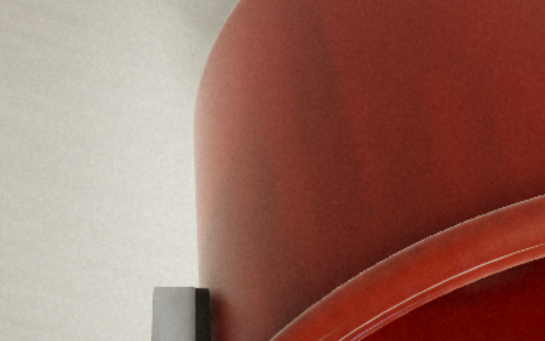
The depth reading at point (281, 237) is 11.0 cm.
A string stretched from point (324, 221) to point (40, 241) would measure 11.0 cm.
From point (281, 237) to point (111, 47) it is 8.0 cm.
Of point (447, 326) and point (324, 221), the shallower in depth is point (324, 221).
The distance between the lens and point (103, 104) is 18.6 cm.
